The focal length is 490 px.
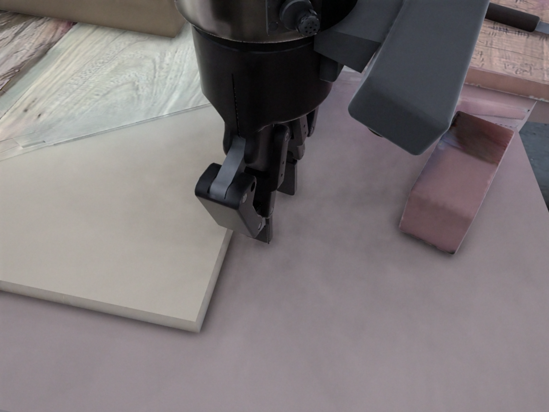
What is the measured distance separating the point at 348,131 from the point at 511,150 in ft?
0.463

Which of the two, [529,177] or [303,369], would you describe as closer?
[303,369]

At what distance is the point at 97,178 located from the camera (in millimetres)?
386

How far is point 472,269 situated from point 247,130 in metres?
0.203

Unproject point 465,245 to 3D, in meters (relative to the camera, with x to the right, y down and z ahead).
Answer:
(0.143, 0.030, 0.365)

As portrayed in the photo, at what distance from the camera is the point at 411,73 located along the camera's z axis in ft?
0.616

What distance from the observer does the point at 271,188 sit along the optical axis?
30.4 cm

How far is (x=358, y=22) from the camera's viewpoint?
214mm

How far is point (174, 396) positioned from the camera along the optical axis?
30.1cm

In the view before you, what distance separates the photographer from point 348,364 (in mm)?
312

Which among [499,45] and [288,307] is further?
[499,45]

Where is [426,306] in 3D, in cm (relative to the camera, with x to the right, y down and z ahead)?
(10.4, 6.9, 33.6)

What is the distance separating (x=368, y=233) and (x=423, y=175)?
0.062 meters

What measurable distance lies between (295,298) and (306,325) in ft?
0.067

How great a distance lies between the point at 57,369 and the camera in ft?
1.026

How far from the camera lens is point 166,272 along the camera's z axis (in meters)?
0.334

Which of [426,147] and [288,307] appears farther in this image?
[288,307]
